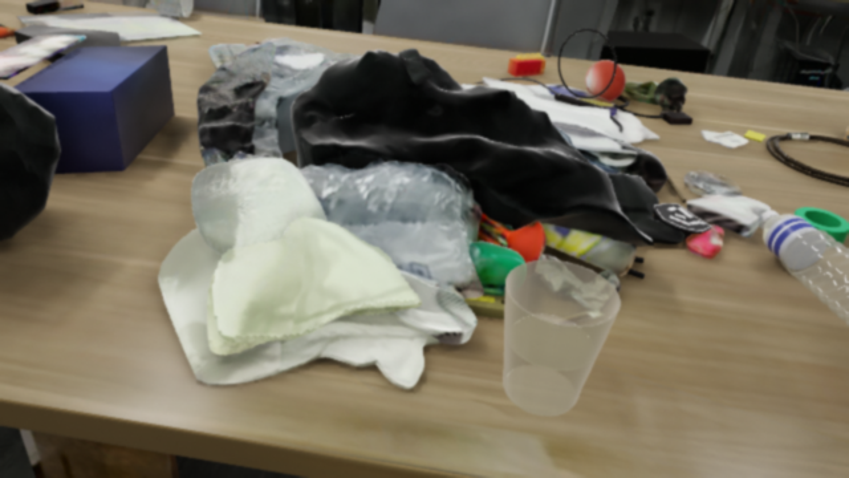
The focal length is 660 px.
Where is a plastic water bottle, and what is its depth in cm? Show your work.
Location: (809, 262)
Endpoints: (800, 281), (835, 241)
Size in the image = sqrt((835 - 800)^2 + (281 - 241)^2) = 53 px
Actual size: about 5.6 cm
Distance from the camera = focal length * actual size / size in the image = 660 * 5.6 / 53 = 69.7 cm
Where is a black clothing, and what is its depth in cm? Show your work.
Location: (360, 117)
Endpoints: (300, 92), (653, 193)
Size in the image = sqrt((653 - 300)^2 + (193 - 92)^2) = 367 px
Actual size: about 47.2 cm
Distance from the camera = focal length * actual size / size in the image = 660 * 47.2 / 367 = 84.9 cm
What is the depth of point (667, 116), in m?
1.190
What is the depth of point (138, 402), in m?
0.519
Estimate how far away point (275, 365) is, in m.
0.559
